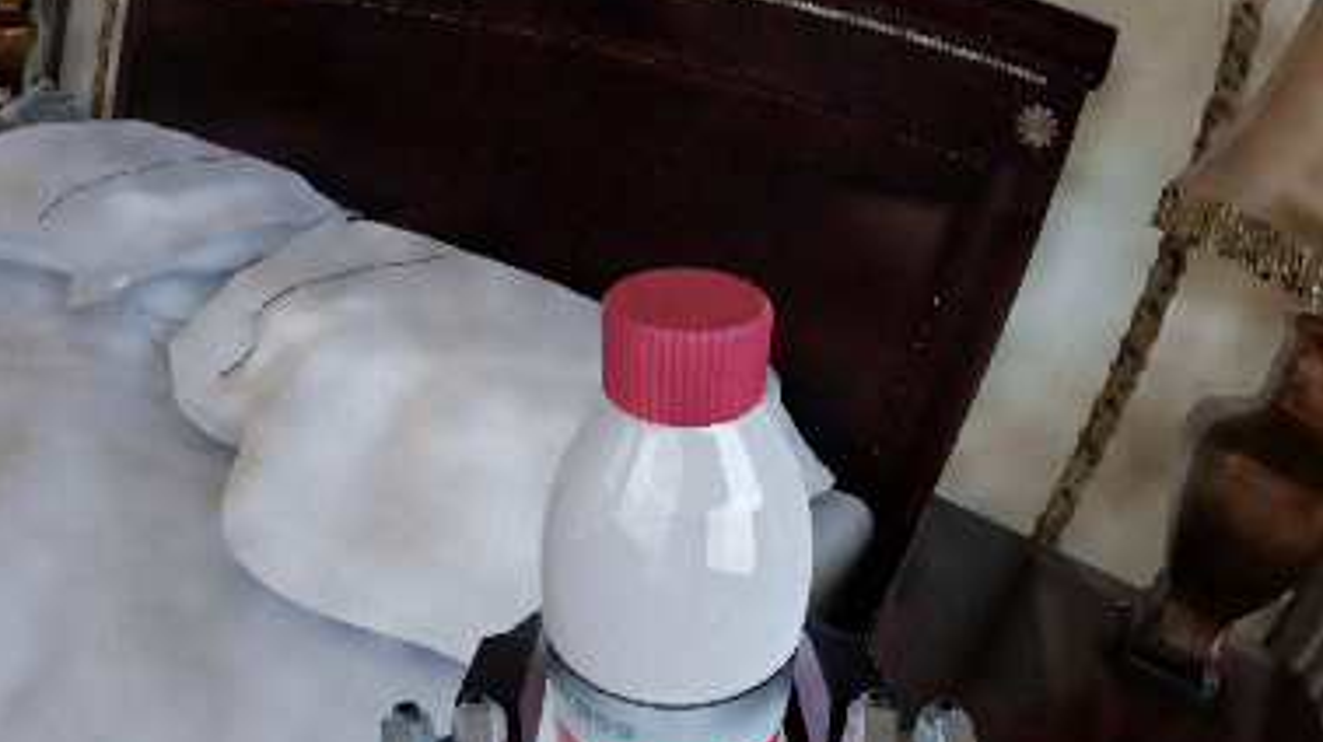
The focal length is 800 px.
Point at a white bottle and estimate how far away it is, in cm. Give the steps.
Pixel: (705, 701)
Edges: (542, 600), (807, 600)
Size in pixels = 807 − 542 = 265 px
Real size ≈ 5.7 cm
Depth = focal length × real size ÷ size in pixels = 800 × 5.7 ÷ 265 = 17.2 cm
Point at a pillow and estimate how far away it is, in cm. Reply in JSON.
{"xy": [106, 232], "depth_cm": 91.1}
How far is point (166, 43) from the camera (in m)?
1.421
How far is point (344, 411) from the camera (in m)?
0.682
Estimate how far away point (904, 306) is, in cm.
89.6
